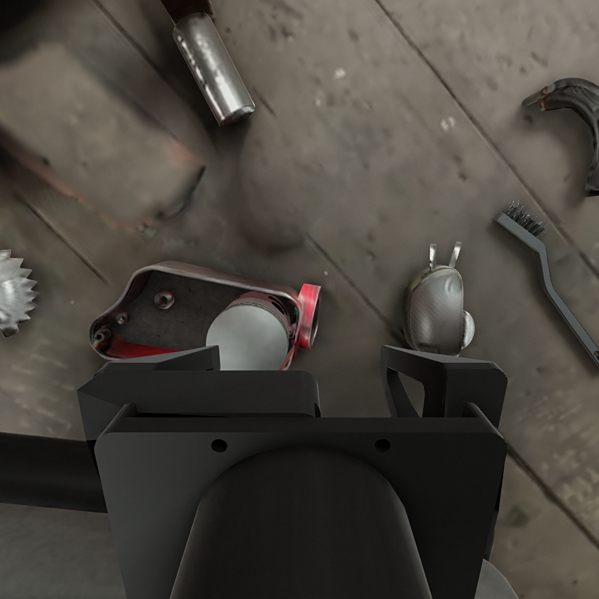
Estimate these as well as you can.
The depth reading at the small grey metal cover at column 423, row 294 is 33.6 cm.
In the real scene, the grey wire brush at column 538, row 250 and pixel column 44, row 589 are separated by 45.4 cm, point to point.
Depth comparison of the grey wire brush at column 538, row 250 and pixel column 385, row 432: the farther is the grey wire brush at column 538, row 250.
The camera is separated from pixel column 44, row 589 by 21.9 cm.
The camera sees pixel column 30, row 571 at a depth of 22.4 cm.
